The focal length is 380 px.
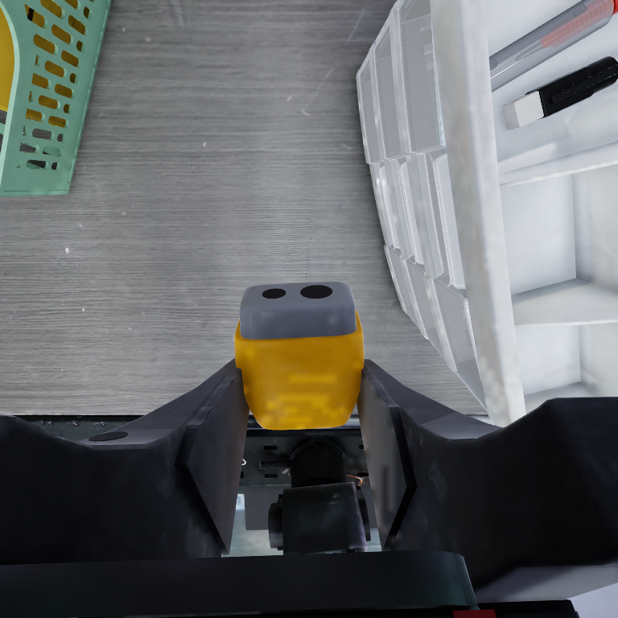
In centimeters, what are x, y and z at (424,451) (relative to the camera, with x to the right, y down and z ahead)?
(2.2, 2.7, 7.3)

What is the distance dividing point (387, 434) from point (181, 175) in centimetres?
33.9

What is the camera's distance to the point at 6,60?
0.878ft

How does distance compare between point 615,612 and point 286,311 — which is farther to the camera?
point 615,612

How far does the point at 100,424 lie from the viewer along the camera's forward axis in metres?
0.440

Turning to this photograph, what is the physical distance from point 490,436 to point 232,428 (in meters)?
0.084

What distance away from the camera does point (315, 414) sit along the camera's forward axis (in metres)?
0.135

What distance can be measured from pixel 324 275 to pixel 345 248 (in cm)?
3.5

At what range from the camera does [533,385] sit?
219 mm

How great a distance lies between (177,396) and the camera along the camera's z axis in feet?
1.425

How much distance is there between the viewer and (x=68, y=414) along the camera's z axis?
0.438 metres

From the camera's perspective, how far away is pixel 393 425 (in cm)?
8.7

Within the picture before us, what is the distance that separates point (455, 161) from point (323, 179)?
0.210 metres

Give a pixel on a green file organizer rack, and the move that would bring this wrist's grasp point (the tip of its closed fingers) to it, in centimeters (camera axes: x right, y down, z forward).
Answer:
(47,183), offset (-22.0, -12.4, 18.2)

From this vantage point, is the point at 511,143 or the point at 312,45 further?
the point at 312,45

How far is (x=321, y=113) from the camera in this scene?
34.7 centimetres

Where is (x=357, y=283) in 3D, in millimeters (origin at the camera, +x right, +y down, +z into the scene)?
(51, -27, 399)

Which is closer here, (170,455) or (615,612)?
(170,455)
